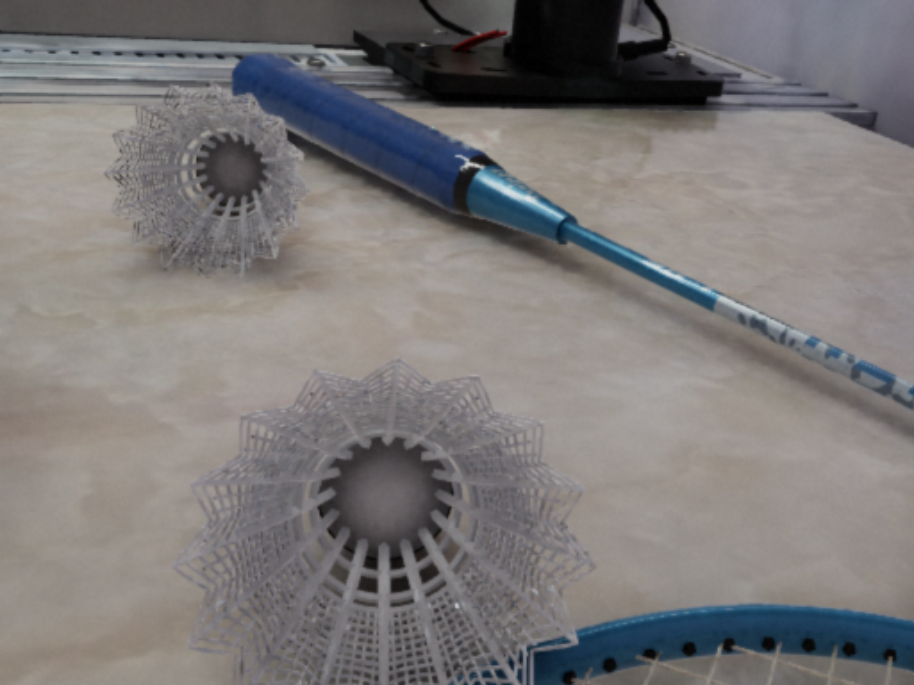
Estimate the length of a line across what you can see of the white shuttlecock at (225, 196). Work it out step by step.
Physical size ≈ 5.4 cm
Opposite edges: (137, 124), (279, 241)
Size in pixels = √((279 - 137)² + (241 - 124)²) = 184 px
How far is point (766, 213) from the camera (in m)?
0.511
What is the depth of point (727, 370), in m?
0.349
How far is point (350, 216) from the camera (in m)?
0.428
